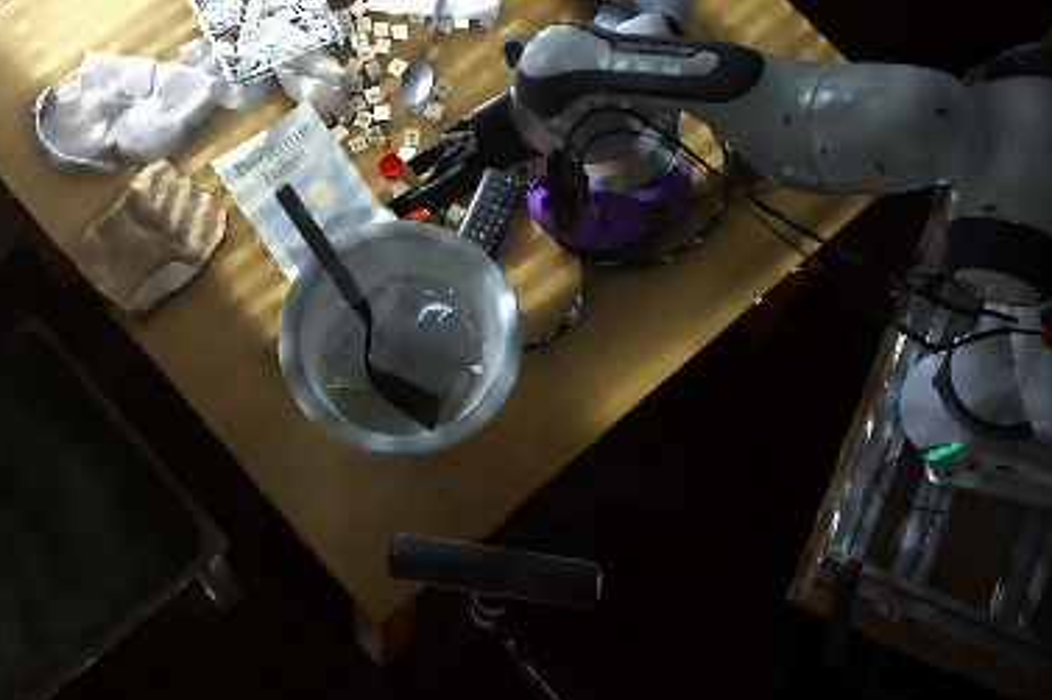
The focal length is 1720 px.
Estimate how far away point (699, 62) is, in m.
1.455
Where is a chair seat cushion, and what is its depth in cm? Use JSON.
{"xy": [29, 578], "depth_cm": 217.8}
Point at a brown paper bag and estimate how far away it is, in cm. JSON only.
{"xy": [132, 257], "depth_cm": 204.2}
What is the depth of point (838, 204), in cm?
211.2
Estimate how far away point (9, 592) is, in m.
2.171
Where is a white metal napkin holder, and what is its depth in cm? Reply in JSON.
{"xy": [260, 6], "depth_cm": 211.3}
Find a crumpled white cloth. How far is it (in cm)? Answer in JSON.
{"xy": [149, 129], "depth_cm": 207.7}
